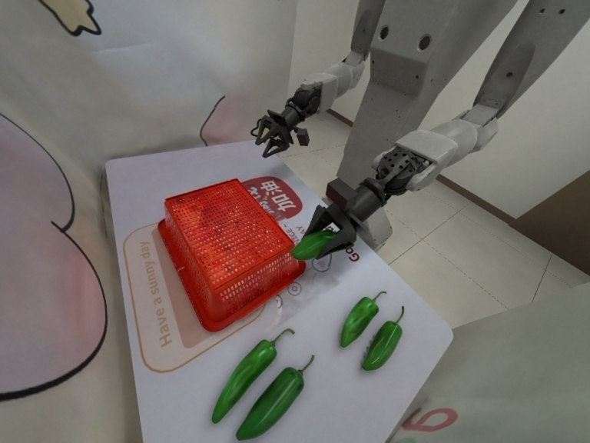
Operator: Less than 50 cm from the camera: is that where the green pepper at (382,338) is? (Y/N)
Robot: Y
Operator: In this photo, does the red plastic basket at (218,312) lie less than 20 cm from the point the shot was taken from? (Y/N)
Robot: N
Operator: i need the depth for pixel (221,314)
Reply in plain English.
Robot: 38 cm from the camera.
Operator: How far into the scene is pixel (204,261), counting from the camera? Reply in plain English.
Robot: The camera is 37 cm from pixel (204,261).
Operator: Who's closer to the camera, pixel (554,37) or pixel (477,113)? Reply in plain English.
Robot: The nearer one is pixel (554,37).
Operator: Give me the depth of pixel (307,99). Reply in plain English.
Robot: 56 cm from the camera.
